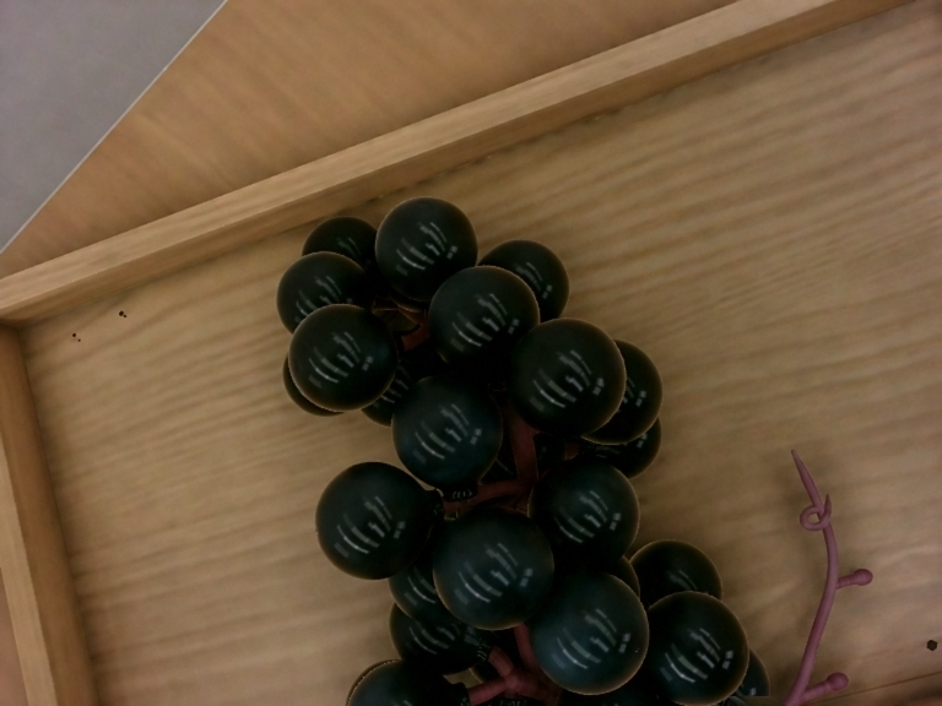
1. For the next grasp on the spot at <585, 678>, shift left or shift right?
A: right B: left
A
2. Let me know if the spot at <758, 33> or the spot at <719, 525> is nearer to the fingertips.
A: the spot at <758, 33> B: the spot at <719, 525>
B
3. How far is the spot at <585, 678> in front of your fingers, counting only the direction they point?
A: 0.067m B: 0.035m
B
